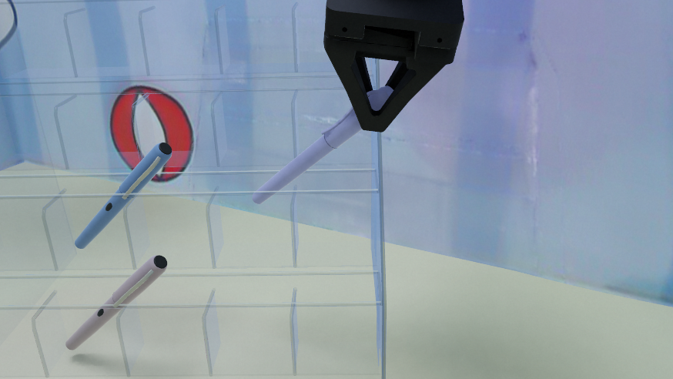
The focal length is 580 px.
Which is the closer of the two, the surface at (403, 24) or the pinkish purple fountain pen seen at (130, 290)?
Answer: Should be the surface at (403, 24).
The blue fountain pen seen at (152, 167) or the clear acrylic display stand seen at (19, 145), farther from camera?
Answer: The clear acrylic display stand is further away.
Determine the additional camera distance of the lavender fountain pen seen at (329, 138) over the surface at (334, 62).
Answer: About 6.4 cm.
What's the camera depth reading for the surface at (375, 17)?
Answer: Looks like 26.9 cm.
